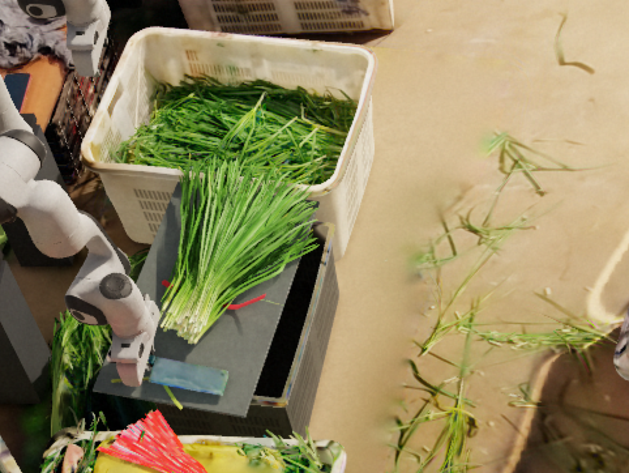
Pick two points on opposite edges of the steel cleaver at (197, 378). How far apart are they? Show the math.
True size ≈ 17.6 cm
Edges: (152, 369), (226, 384)
Apparent size = √((226 - 152)² + (384 - 369)²) = 76 px
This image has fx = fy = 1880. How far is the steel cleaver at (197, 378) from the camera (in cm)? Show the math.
Distance from the camera = focal length × true size / apparent size = 1880 × 17.6 / 76 = 435.4 cm
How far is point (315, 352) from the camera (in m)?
4.444
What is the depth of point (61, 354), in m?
4.344
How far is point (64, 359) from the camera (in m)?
4.378
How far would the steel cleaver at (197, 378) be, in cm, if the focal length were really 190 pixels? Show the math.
Distance from the camera = focal length × true size / apparent size = 190 × 17.6 / 76 = 44.0 cm
